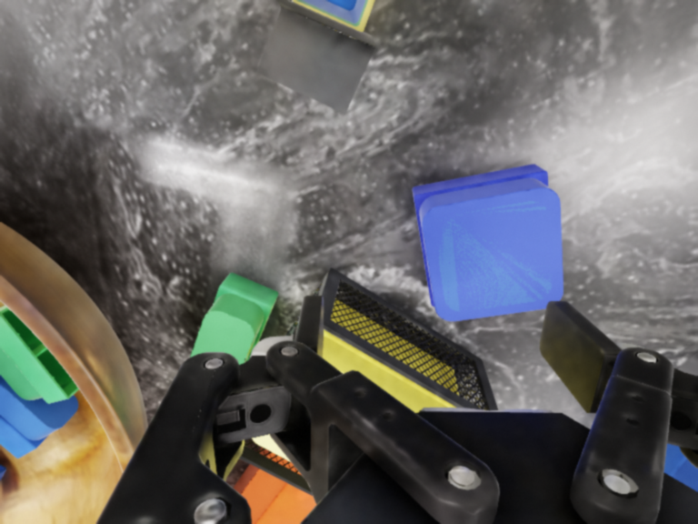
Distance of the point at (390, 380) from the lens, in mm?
225
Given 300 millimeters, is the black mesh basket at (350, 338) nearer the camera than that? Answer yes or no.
Yes.
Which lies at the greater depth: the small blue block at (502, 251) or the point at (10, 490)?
point at (10, 490)
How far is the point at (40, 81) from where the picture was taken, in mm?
226
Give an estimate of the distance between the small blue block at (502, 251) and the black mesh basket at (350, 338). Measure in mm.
80
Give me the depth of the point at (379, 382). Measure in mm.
218
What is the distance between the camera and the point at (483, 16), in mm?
198
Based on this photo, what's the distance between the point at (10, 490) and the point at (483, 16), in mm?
454
